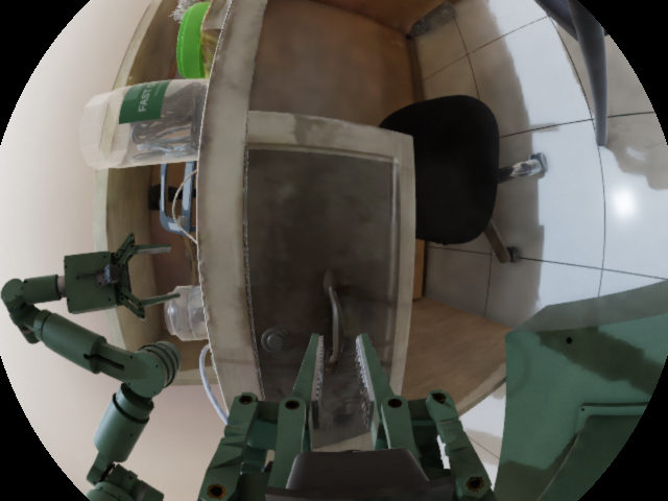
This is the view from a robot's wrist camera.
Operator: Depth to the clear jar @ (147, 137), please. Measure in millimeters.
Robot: It's roughly 158mm from the lens.
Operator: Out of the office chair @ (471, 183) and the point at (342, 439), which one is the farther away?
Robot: The office chair @ (471, 183) is the more distant one.
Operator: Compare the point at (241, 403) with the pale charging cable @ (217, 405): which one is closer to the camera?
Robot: The point at (241, 403) is nearer the lens.
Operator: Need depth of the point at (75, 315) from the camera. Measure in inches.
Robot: That's 19.4in.
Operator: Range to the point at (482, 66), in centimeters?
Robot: 60.0cm or so.
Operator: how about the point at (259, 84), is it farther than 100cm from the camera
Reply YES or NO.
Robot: NO
